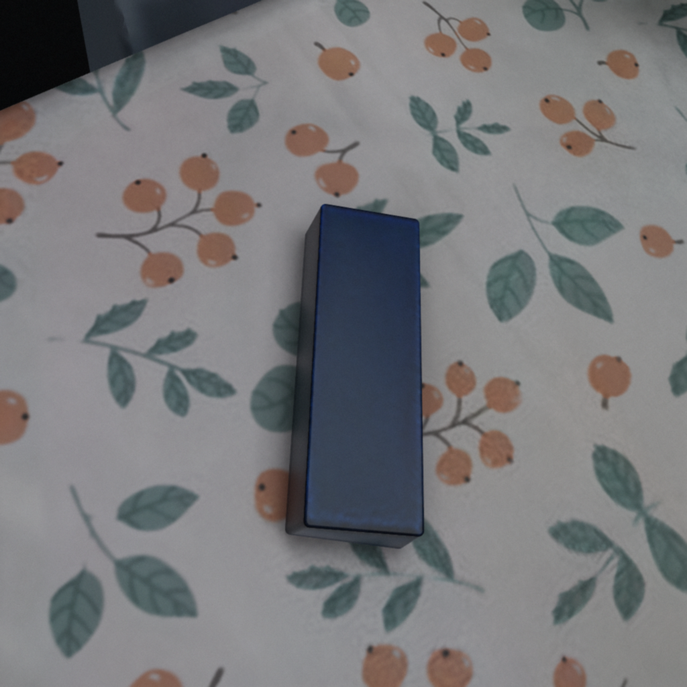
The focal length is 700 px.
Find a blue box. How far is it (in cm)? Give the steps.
Location: (374, 442)
Endpoints: (354, 541), (376, 212)
Apparent size = sqrt((376 - 354)^2 + (541 - 212)^2) = 330 px
Real size: about 15.7 cm
Depth = focal length * real size / apparent size = 700 * 15.7 / 330 = 33.3 cm
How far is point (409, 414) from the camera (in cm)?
31.2
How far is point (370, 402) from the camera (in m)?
0.310
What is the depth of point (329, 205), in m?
0.343
